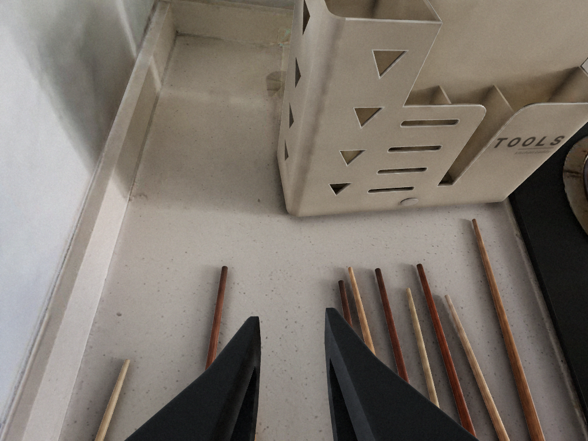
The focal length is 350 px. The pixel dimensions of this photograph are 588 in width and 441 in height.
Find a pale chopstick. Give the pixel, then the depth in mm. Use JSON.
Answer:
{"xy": [419, 338], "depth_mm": 271}

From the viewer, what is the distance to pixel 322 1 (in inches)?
6.83

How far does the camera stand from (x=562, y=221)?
34.0 cm

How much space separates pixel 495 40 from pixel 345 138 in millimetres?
122

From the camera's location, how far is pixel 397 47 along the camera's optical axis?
0.184 metres

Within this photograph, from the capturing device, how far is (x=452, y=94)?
0.275 metres

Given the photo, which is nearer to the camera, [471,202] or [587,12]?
[587,12]

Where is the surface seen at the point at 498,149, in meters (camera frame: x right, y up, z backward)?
(0.159, 0.055, -0.275)

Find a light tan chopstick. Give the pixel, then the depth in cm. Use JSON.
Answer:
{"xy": [361, 315], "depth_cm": 27.4}

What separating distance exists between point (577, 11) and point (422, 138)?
124mm

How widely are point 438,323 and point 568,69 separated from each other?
0.220m

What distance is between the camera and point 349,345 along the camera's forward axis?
82mm

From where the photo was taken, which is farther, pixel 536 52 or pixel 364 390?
pixel 536 52

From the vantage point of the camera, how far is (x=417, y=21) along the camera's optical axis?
0.569 feet

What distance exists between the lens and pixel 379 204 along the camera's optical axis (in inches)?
12.45

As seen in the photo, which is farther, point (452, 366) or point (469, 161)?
point (469, 161)

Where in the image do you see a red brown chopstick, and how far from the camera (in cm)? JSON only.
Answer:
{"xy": [219, 306], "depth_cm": 26.3}

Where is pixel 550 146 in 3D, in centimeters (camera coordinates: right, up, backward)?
(20.5, 5.9, -28.2)

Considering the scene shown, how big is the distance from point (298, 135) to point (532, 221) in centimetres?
24.8

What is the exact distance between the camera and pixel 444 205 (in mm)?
338
